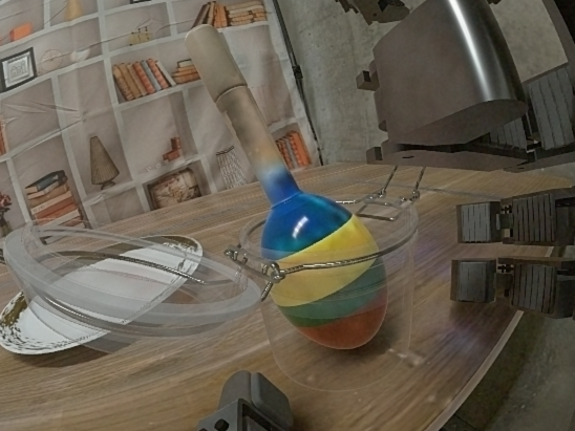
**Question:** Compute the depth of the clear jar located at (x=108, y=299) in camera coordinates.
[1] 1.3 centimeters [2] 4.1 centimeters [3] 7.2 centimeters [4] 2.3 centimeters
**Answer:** [2] 4.1 centimeters

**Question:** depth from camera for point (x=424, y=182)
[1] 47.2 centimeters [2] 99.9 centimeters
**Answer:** [1] 47.2 centimeters

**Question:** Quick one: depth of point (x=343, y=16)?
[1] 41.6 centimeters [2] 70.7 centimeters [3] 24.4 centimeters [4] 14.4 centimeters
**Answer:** [2] 70.7 centimeters

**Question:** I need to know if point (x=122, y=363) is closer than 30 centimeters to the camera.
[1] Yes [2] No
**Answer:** [1] Yes

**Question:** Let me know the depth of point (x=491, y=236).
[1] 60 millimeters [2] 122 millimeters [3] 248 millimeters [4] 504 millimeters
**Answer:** [2] 122 millimeters

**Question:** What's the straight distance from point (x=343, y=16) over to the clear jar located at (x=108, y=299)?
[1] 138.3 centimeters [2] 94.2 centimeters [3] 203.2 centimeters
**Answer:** [2] 94.2 centimeters

